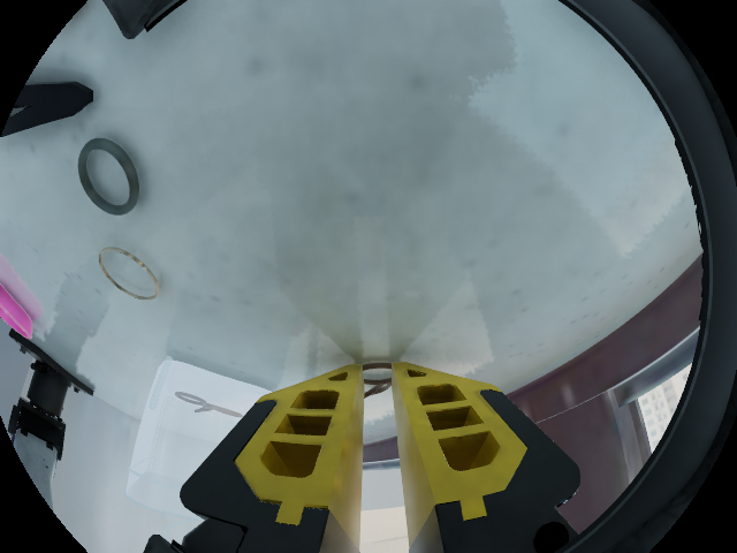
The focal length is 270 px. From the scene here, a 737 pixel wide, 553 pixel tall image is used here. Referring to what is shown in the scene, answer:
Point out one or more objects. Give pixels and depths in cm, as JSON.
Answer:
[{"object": "dark grey ring", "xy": [81, 166], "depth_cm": 2.7}]

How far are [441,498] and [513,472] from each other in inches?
0.50

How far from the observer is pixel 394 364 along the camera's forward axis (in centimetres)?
8.5

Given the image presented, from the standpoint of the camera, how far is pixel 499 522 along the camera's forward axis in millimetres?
23

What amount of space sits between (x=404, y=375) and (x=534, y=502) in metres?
0.05

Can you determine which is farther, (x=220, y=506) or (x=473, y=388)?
(x=473, y=388)

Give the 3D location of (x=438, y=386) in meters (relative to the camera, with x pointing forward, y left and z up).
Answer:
(0.068, -0.019, -0.030)

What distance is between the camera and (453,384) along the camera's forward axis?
0.220 ft

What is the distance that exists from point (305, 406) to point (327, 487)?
3.8 cm

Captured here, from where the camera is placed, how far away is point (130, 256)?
1.79 inches

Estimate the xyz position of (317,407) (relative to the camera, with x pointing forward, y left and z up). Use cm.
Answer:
(7.2, 1.5, -3.8)

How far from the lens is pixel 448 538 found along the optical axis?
0.075 ft

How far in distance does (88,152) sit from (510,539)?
89 mm

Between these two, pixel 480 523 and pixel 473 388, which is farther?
pixel 473 388

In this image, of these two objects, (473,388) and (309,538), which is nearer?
(309,538)

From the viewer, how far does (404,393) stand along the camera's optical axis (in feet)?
0.21

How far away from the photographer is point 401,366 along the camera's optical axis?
0.08 meters

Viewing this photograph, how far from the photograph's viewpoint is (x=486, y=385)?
0.208ft
